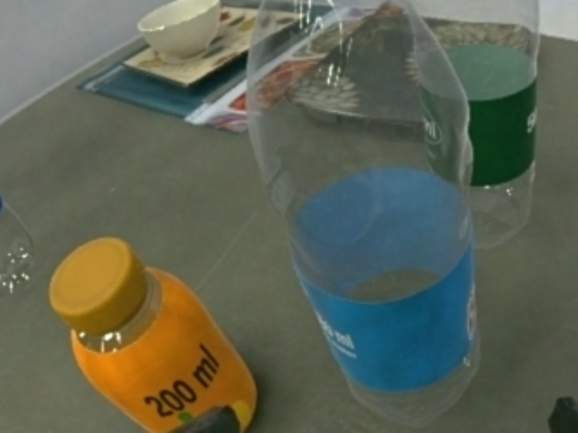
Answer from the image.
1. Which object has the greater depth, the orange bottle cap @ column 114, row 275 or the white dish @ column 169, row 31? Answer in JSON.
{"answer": "white dish"}
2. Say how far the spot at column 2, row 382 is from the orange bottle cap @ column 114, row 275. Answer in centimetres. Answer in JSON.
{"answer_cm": 21.9}
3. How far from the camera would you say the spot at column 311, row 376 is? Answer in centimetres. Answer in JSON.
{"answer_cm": 24.9}
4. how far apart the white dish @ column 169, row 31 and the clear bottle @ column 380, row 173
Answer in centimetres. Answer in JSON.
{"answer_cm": 52.6}
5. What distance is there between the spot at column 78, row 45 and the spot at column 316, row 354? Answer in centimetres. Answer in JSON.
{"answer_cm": 77.3}
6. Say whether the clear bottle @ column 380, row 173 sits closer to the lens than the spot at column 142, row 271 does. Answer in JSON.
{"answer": true}
